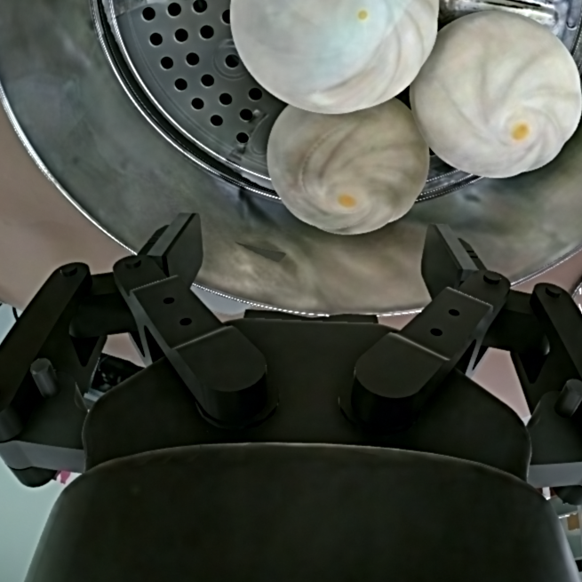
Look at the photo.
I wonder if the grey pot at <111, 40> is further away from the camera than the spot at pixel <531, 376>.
yes
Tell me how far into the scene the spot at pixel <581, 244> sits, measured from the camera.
roughly 5.1 in
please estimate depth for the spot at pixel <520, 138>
roughly 5.2 in
